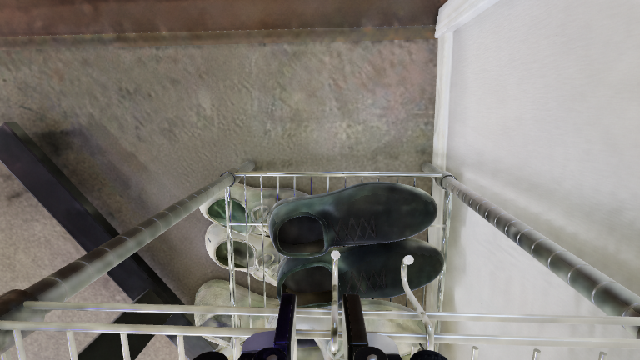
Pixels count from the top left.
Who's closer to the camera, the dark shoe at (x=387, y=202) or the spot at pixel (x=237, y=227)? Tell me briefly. It looks like the dark shoe at (x=387, y=202) is nearer.
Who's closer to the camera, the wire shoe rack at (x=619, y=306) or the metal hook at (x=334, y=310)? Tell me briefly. It looks like the metal hook is nearer.
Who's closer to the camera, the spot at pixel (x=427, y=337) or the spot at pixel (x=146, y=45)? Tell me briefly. It looks like the spot at pixel (x=427, y=337) is nearer.
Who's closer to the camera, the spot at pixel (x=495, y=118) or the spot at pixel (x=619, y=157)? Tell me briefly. It looks like the spot at pixel (x=619, y=157) is nearer.
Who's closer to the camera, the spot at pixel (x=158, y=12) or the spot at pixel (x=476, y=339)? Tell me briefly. It looks like the spot at pixel (x=476, y=339) is nearer.
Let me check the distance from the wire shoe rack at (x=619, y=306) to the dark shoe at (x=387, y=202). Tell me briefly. It comes to 34.1 centimeters.
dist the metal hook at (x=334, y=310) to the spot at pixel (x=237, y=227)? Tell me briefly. Estimated: 58.0 centimeters.
